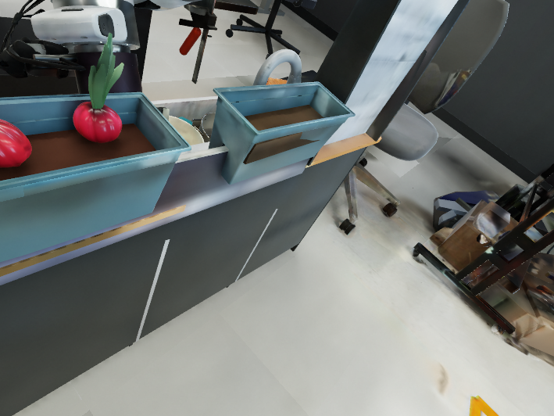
Q: camera to the spot at pixel x=67, y=394 longer than camera to the red vegetable near x=96, y=128? Write 1 for yes and 0 for no.
A: 1
Q: I'd like the distance from the camera to the teal rectangular container near x=294, y=130.
A: Approximately 53.6 cm.
Q: depth of the grey faucet spout near x=265, y=68
A: Approximately 56.8 cm.
Q: How far does the spot at pixel x=547, y=372 lie from the point of view of this shot?
A: Approximately 148.3 cm.
